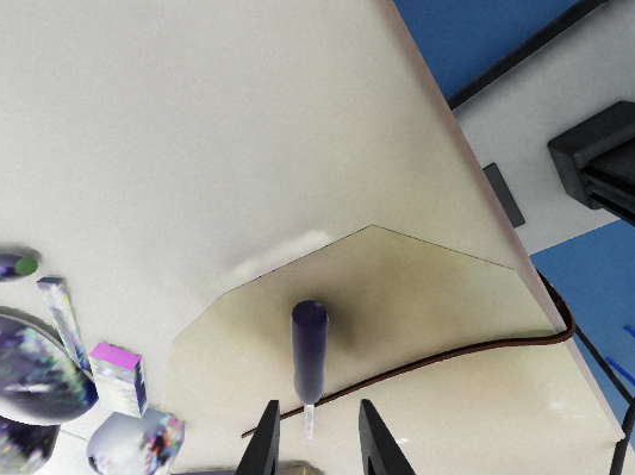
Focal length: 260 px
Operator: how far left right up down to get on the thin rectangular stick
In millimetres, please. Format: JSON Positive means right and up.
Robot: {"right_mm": -115, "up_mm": 9}
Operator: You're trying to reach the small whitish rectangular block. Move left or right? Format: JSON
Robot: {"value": "left"}
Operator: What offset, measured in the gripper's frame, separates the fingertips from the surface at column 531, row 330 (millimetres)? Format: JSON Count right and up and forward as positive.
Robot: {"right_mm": 72, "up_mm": 31, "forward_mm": 6}
